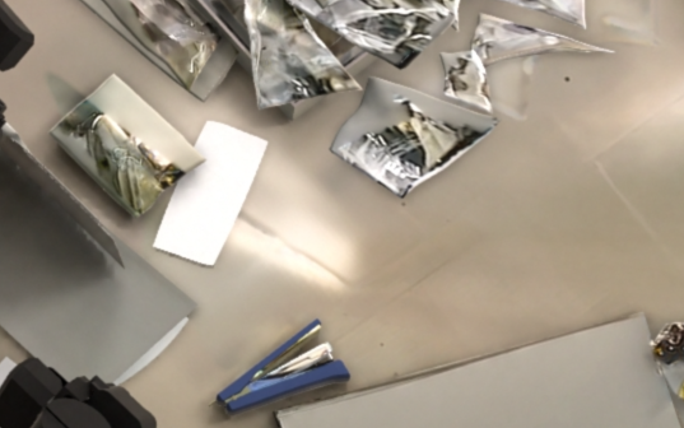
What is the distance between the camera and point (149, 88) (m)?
2.61 m.
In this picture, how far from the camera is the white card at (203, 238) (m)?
2.56 m.
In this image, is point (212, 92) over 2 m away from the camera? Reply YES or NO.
YES.
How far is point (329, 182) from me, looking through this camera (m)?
2.59 m.
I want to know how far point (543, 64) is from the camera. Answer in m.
2.65 m.
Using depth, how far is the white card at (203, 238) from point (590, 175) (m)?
0.37 m.
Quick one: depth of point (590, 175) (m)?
2.62 m.
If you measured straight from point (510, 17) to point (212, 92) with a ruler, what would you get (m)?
0.30 m.
